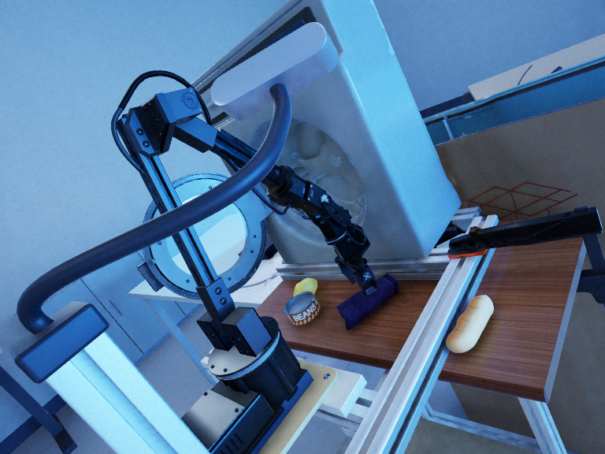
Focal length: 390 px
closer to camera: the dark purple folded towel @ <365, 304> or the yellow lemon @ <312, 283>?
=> dark purple folded towel
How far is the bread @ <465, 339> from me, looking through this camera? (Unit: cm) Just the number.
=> 48
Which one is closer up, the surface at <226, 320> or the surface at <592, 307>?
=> surface at <226, 320>
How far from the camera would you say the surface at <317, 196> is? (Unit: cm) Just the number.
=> 58
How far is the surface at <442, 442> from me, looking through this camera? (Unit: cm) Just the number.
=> 105
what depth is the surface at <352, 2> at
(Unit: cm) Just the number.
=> 56
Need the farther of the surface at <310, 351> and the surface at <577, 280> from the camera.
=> surface at <310, 351>
